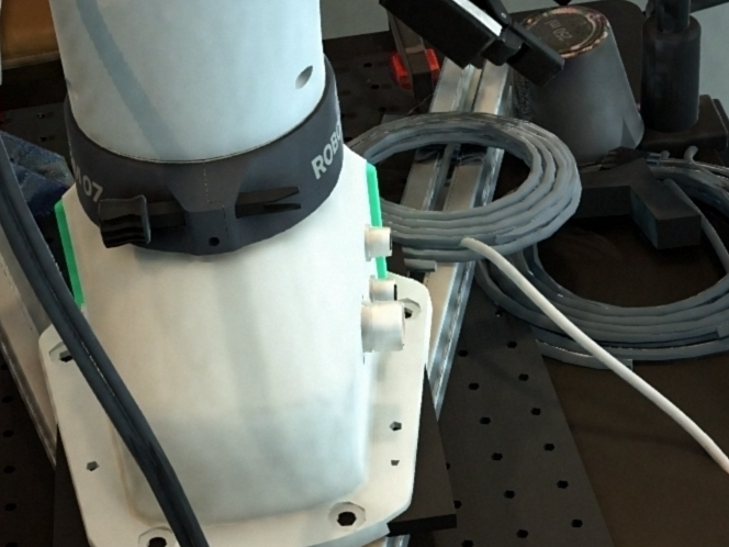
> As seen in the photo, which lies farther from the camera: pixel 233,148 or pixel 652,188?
Pixel 652,188
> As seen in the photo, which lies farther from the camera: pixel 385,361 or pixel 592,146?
Pixel 592,146
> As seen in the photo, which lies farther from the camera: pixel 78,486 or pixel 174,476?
Pixel 78,486
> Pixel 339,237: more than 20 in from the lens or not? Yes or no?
Yes
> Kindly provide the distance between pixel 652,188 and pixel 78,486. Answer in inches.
14.5 in
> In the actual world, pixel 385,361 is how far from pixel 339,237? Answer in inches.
3.2 in
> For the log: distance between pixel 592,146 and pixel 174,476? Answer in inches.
16.7 in
